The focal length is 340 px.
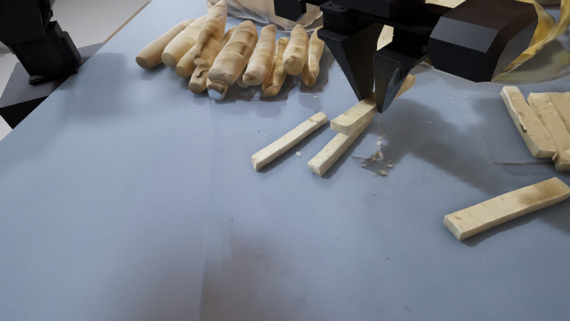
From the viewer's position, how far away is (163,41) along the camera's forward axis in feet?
1.593

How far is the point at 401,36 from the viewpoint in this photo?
0.240m

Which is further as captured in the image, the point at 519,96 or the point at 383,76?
the point at 519,96

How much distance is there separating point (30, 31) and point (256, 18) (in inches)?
12.07

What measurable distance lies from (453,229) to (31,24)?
0.525 meters

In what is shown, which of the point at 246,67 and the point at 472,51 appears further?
the point at 246,67

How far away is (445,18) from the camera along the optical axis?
199 mm

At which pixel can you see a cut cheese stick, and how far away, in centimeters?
[350, 121], 28.4 centimeters

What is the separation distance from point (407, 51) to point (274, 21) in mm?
320

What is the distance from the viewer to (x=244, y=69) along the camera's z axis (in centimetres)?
41.6

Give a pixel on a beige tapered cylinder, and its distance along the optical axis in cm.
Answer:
(206, 52), 43.6 cm

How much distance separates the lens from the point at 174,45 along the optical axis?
0.465 metres

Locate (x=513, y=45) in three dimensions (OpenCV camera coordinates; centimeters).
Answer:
(12.9, -6.5, 19.3)

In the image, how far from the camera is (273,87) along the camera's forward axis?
1.276ft

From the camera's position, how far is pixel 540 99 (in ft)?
1.112

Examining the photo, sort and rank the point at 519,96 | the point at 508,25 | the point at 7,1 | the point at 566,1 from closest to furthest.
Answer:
1. the point at 508,25
2. the point at 519,96
3. the point at 566,1
4. the point at 7,1

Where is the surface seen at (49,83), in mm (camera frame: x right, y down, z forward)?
(-335, -109, 486)

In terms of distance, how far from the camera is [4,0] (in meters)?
0.405

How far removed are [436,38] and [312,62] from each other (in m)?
0.220
